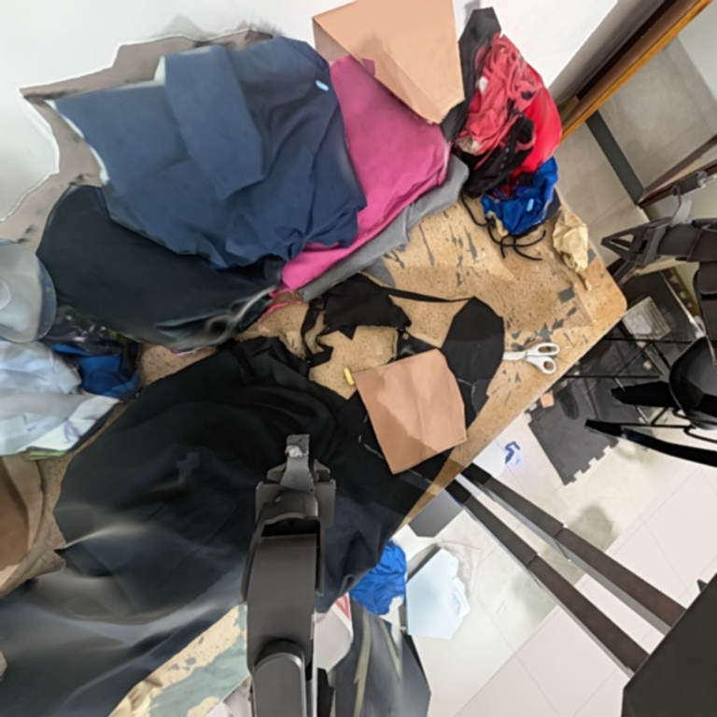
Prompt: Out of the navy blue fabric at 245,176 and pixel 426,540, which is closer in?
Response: The navy blue fabric at 245,176

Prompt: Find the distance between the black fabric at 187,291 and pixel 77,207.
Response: Around 20.4 cm

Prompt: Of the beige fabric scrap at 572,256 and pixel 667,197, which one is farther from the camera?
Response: Pixel 667,197

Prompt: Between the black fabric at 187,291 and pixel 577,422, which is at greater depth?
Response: Pixel 577,422

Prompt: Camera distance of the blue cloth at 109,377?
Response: Around 43.0 cm

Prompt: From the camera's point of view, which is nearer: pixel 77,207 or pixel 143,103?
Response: Pixel 143,103

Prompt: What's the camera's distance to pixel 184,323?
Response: Around 35.2 cm

